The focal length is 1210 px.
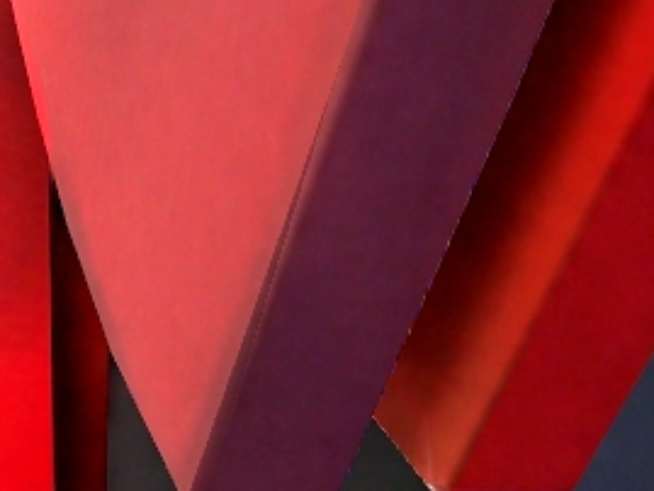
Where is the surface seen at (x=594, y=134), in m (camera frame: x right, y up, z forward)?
(0.029, 0.012, 0.133)

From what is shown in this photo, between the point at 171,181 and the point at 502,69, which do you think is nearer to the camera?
the point at 502,69

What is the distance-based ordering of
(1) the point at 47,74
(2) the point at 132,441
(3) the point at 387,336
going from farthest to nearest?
1. (2) the point at 132,441
2. (1) the point at 47,74
3. (3) the point at 387,336

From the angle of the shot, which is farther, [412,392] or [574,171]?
[412,392]

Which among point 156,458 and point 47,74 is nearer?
point 47,74

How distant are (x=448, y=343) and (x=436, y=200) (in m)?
0.03

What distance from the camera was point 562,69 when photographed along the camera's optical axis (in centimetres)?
14.0

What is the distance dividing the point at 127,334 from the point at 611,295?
8.0 centimetres

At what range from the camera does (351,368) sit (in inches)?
5.80

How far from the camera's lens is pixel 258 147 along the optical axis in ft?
0.47

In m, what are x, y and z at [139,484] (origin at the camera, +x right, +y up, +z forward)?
(-0.055, -0.071, 0.358)

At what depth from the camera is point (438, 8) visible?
12.1 cm

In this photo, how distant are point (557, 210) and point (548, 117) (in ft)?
0.04

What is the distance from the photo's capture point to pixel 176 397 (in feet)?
0.54

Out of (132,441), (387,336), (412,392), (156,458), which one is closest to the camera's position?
(387,336)

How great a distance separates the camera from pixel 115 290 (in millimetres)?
200

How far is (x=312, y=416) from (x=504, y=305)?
27 millimetres

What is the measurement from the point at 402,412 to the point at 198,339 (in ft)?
0.10

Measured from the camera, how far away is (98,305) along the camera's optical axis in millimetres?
211

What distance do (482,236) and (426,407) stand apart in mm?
25

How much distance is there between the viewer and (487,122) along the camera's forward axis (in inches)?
5.16

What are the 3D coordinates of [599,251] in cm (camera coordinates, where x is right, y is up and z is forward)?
(3.1, -0.1, 13.9)

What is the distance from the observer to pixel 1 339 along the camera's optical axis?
0.34 metres
